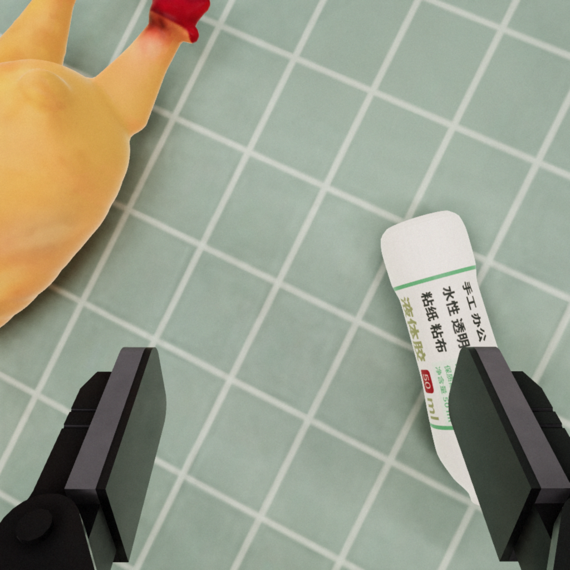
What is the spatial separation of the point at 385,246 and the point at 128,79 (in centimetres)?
11.8

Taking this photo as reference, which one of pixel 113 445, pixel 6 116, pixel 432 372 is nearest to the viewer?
pixel 113 445

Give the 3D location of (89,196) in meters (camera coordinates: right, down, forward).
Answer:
(-0.073, -0.033, 0.193)

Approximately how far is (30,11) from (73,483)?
195 mm

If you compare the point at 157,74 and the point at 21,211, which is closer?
the point at 21,211

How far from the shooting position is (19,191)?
177 mm

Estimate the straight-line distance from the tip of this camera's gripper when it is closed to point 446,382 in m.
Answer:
0.091

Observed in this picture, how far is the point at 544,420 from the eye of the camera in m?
0.100

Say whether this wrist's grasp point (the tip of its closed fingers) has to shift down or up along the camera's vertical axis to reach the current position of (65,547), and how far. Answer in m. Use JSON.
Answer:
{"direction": "down", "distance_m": 0.017}

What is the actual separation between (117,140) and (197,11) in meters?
0.059

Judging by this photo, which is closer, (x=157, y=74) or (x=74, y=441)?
(x=74, y=441)

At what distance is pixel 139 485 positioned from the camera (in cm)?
10.2

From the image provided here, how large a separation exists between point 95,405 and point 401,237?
130mm

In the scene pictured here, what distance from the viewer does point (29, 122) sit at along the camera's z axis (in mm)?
171

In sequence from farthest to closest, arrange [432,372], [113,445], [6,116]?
[432,372]
[6,116]
[113,445]

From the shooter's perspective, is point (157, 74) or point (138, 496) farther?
point (157, 74)

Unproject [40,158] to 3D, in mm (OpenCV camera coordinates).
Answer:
(-83, -43, 176)

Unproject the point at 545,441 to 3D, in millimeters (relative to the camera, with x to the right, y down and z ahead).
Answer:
(46, 27, 91)

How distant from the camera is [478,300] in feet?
0.638

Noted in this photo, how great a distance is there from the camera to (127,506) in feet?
0.310

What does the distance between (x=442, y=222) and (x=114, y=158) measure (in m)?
0.125

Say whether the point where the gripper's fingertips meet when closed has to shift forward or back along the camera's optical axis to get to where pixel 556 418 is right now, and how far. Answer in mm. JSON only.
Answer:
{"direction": "back", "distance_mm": 20}

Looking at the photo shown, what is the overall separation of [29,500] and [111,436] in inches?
0.62

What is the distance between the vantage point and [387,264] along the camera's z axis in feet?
0.672

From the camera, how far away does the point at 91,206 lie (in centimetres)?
19.7

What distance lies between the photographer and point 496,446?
0.317ft

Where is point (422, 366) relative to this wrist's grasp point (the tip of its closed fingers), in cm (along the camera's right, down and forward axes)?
(4.7, 1.1, 8.0)
